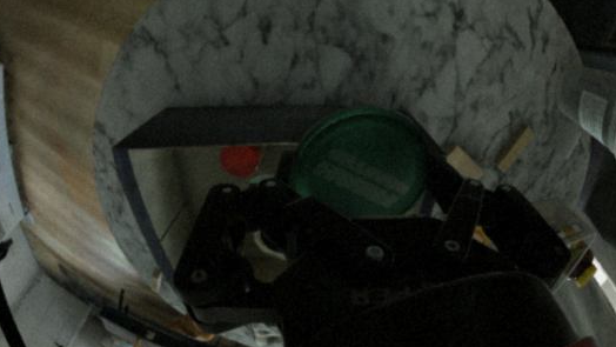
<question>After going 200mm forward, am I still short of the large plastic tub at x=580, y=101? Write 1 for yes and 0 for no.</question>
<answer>0</answer>
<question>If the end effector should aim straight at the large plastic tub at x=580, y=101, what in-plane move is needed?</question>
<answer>Right 342mm; up 45mm</answer>
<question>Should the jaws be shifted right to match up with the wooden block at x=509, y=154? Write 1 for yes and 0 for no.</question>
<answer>1</answer>
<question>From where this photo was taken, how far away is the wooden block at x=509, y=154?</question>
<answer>303mm</answer>
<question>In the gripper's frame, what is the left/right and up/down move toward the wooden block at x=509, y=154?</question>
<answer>Right 259mm; down 56mm</answer>
